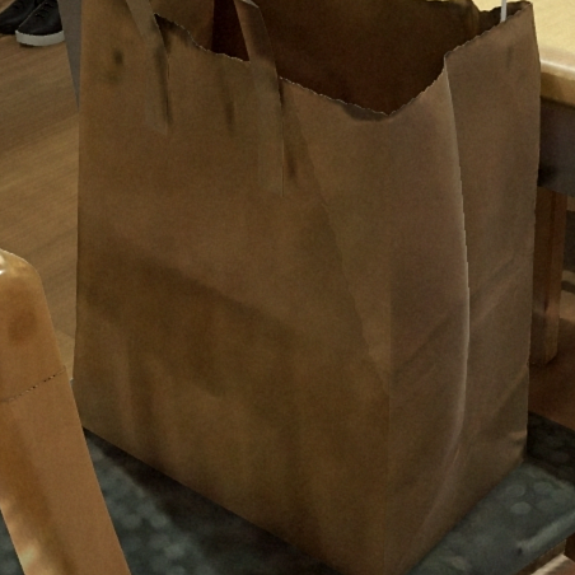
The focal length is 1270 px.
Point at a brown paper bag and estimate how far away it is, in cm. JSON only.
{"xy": [367, 290], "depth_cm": 70.8}
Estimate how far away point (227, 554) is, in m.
0.876
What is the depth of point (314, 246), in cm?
71.8
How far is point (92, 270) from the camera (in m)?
0.910
